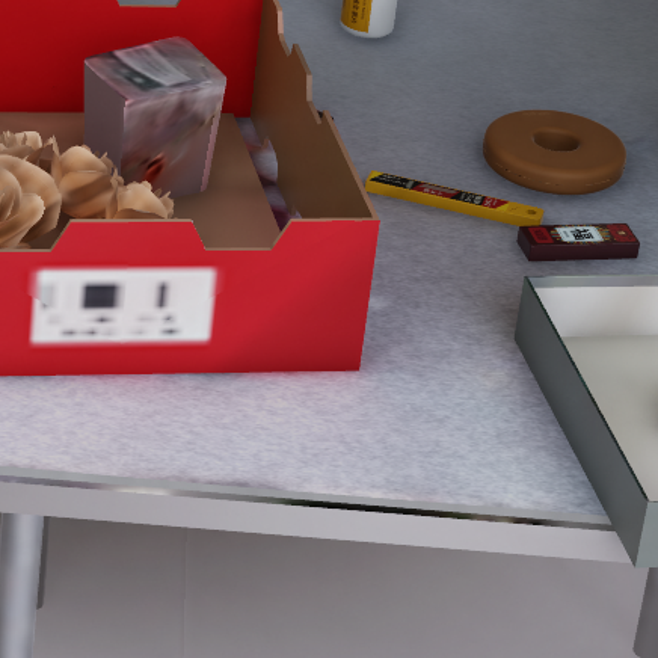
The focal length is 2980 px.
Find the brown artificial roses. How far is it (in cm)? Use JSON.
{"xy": [6, 198], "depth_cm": 161.4}
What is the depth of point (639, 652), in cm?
229.3
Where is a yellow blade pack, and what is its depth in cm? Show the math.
Location: (411, 192)
Edge pixels: (365, 180), (543, 220)
Span in pixels = √((543 - 365)² + (220 - 180)²) = 182 px
True span ≈ 10.7 cm
Depth = focal length × true span / span in pixels = 2980 × 10.7 / 182 = 175.2 cm
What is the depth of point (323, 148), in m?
1.634
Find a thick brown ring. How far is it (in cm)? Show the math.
Location: (568, 157)
Edge pixels: (483, 152), (625, 152)
Span in pixels = 625 - 483 = 142 px
True span ≈ 8.6 cm
Depth = focal length × true span / span in pixels = 2980 × 8.6 / 142 = 180.5 cm
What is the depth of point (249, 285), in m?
1.532
